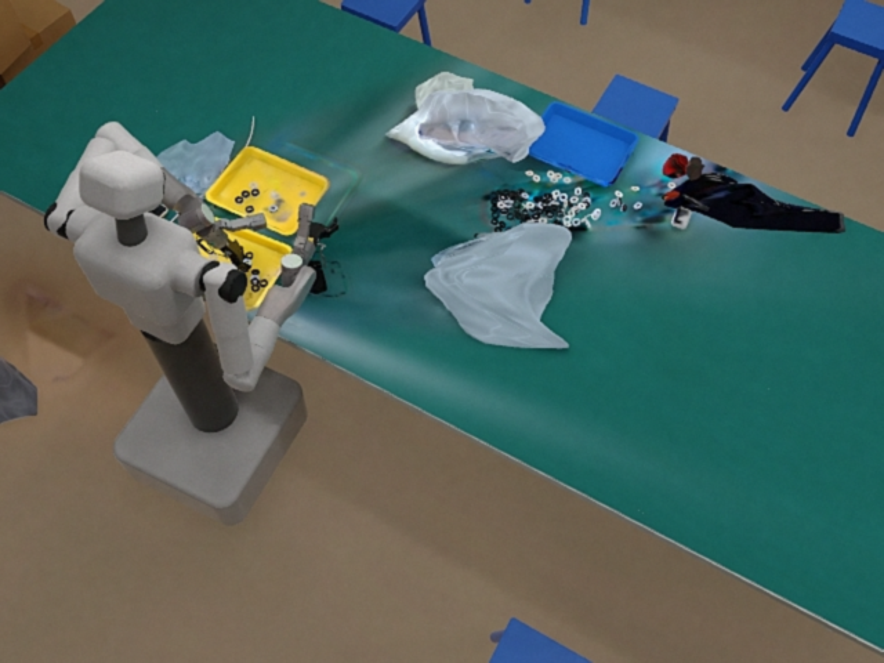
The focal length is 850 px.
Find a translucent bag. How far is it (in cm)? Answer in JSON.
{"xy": [503, 272], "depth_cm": 250.1}
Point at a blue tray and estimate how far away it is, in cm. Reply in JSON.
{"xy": [593, 159], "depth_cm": 287.9}
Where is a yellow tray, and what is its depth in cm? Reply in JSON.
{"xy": [274, 187], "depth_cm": 277.6}
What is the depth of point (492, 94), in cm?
277.3
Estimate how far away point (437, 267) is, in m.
2.521
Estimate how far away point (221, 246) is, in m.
2.394
